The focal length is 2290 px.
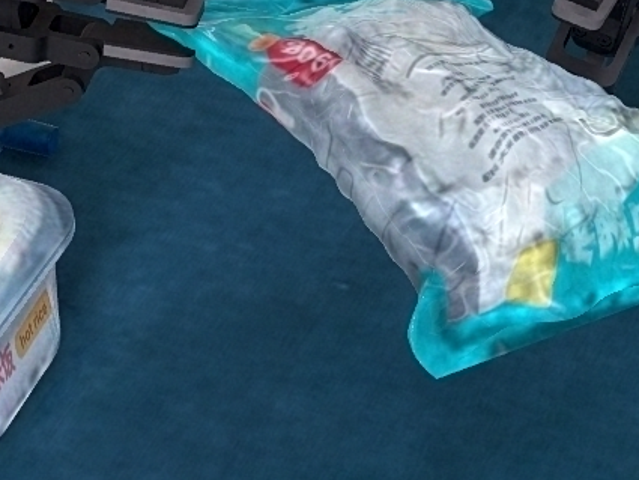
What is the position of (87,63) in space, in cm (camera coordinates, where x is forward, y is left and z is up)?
(95.5, 9.6, 7.3)

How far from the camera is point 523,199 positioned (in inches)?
35.34

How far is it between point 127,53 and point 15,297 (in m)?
0.199

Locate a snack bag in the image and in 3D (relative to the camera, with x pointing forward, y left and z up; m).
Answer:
(444, 160), at (0.907, -0.049, 0.032)

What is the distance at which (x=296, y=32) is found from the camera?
0.950 metres

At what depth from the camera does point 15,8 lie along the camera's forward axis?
3.113ft

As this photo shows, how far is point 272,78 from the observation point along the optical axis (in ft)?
3.064

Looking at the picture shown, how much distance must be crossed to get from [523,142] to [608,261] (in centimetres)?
5.8

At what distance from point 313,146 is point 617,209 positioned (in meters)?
0.125

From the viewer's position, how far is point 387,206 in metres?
0.894

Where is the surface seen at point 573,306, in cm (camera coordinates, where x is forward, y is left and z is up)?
(89.7, -10.0, -2.6)

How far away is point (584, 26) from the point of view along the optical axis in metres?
0.947

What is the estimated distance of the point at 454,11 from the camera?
0.983 m

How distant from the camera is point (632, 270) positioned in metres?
0.918
